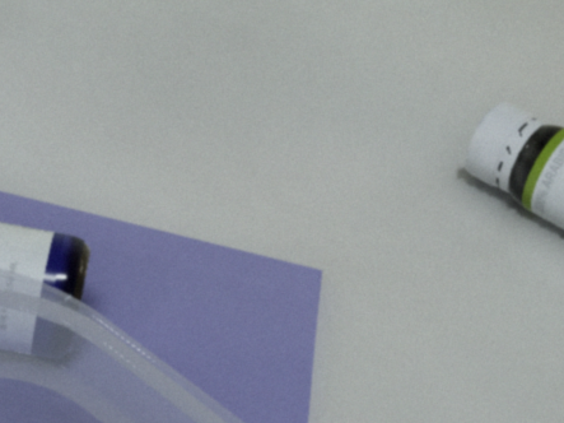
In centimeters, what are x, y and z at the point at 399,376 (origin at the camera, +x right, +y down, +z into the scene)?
(2.5, 3.5, 28.8)

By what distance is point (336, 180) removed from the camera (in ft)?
1.161

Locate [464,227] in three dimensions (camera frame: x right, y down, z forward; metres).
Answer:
(0.046, 0.004, 0.348)

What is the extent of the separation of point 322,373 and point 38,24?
0.161m

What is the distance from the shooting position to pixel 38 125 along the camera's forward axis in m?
0.343

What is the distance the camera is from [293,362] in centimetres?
28.0

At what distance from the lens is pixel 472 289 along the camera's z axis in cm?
32.4

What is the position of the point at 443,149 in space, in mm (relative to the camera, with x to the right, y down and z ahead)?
(45, -17, 383)

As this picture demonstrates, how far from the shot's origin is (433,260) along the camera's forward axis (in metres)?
0.331

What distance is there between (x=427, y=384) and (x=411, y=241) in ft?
0.185

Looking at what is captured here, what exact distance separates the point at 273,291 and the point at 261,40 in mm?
138

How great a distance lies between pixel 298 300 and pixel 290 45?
0.140m

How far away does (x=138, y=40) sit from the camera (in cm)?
39.9

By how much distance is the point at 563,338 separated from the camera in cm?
31.5

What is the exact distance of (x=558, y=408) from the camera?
0.956 ft

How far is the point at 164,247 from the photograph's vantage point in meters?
0.303

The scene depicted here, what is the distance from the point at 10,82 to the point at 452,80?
14.2cm

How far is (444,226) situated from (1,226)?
0.428 ft

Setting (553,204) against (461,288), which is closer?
(461,288)
